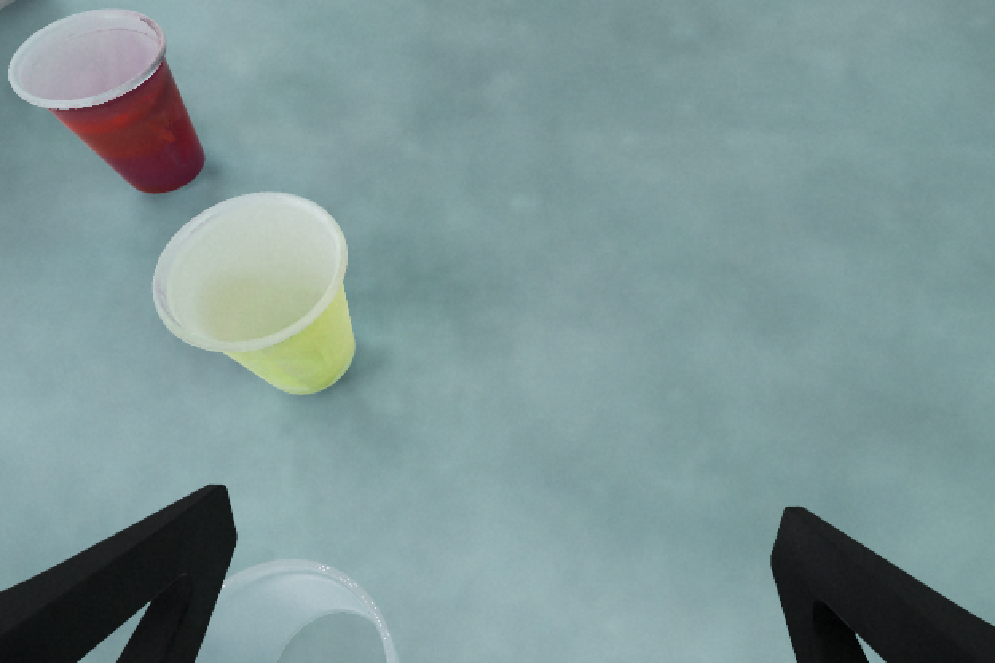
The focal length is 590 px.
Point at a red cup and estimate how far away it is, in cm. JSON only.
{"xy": [147, 134], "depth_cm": 31.5}
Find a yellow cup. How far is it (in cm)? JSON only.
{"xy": [289, 330], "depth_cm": 21.7}
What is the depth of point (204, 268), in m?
0.25
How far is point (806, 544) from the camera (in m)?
0.10
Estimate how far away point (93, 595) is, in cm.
7.3
